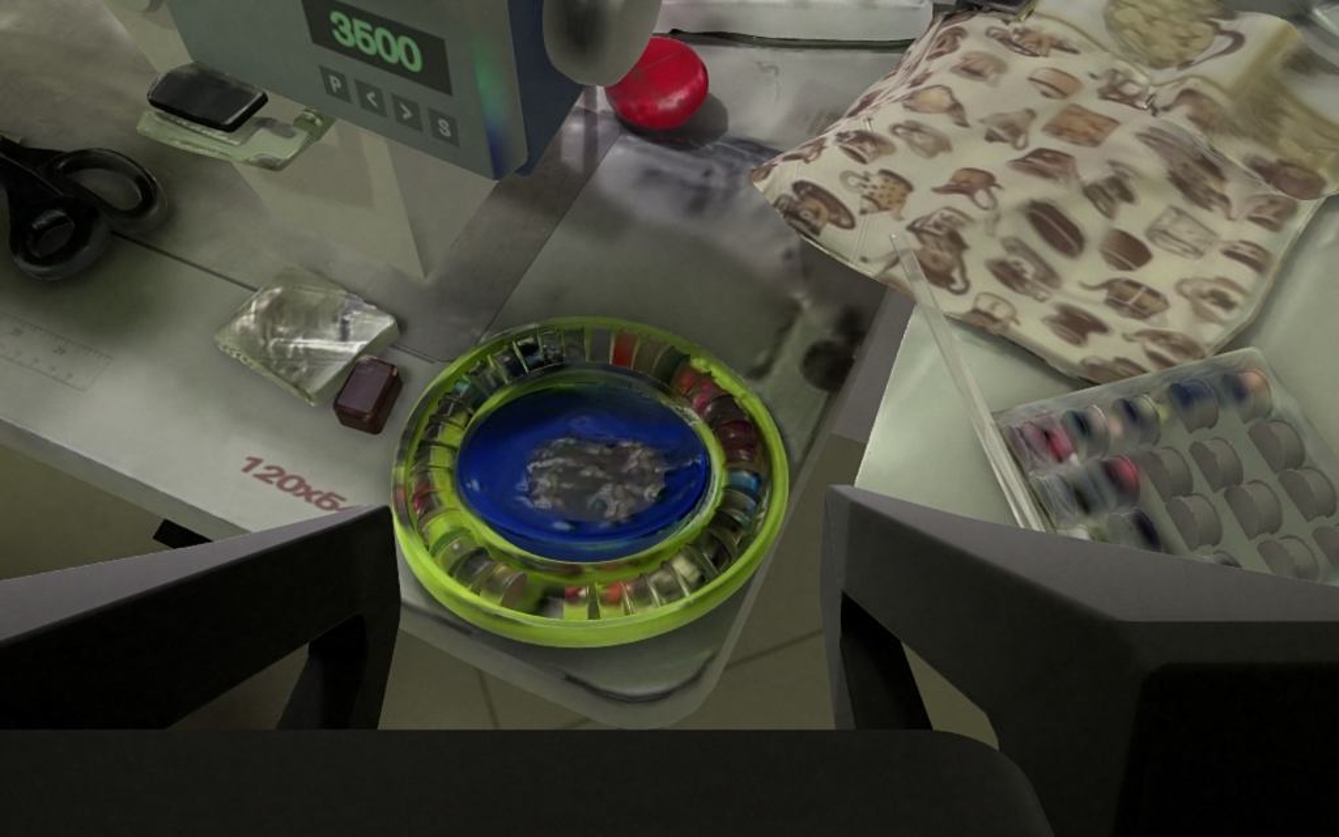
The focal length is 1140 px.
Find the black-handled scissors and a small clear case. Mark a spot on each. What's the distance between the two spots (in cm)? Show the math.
Black-handled scissors: pixel (41, 174), depth: about 57.6 cm
Small clear case: pixel (305, 317), depth: about 52.4 cm
Gap across the image: about 16.9 cm
Depth gap = 57.6 - 52.4 = 5.2 cm
Distance = sqrt(gap across the image^2 + depth gap^2) = sqrt(16.9^2 + 5.2^2) = 17.7 cm
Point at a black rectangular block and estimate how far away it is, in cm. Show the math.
Location: (226, 130)
Opposite edges: (221, 159), (250, 84)
Apparent span = sqrt((250 - 221)^2 + (159 - 84)^2) = 80 px
Real span: about 3.3 cm
Depth = focal length * real span / apparent span = 1140 * 3.3 / 80 = 47.0 cm
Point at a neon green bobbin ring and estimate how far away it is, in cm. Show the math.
Location: (742, 451)
Opposite edges: (391, 481), (788, 481)
Apparent span = 788 - 391 = 397 px
Real span: about 16.3 cm
Depth = focal length * real span / apparent span = 1140 * 16.3 / 397 = 46.8 cm
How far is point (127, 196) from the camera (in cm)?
57.9
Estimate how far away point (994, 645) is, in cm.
6.9
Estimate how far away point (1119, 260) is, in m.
0.47
